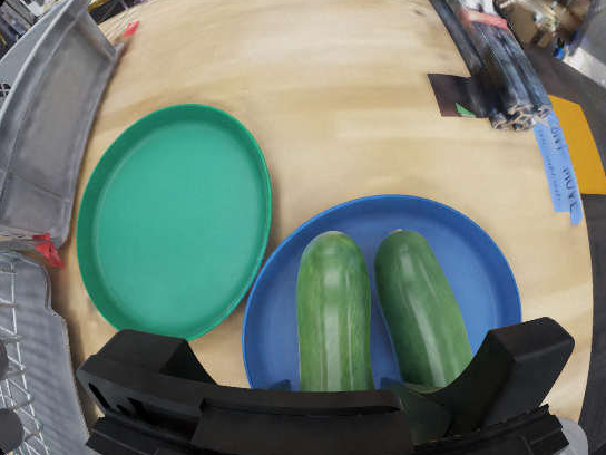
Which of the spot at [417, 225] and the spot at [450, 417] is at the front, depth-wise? It's the spot at [450, 417].
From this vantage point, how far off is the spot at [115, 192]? Roughly 8.0 in from the viewpoint.
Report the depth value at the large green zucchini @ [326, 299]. Somewhere near 5.0 in.
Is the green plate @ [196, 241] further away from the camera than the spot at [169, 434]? Yes.
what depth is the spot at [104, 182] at Roughly 7.9 in from the viewpoint.
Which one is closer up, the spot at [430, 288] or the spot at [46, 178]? It looks like the spot at [430, 288] is nearer.
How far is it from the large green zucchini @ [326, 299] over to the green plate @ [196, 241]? Roughly 4.3 in.
